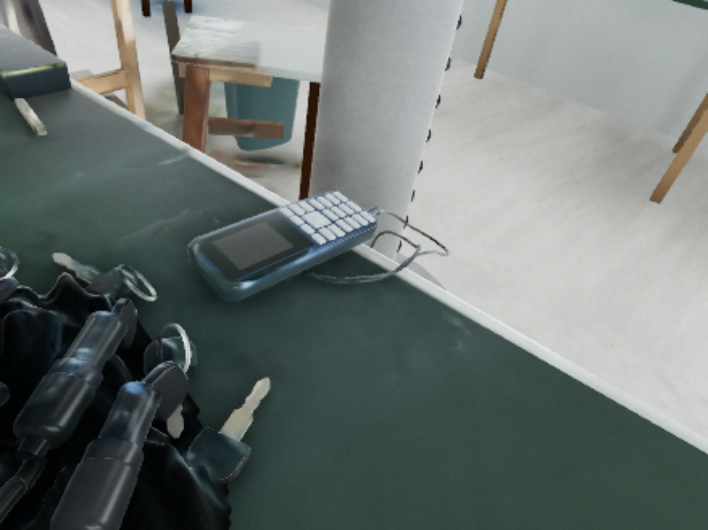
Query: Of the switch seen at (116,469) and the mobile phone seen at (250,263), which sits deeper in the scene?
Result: The mobile phone sits farther back.
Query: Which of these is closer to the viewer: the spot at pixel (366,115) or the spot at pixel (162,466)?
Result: Should be the spot at pixel (162,466).
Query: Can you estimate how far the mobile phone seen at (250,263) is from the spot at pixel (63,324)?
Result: The distance is about 9.3 cm.
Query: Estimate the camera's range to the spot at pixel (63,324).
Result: About 22.7 cm.
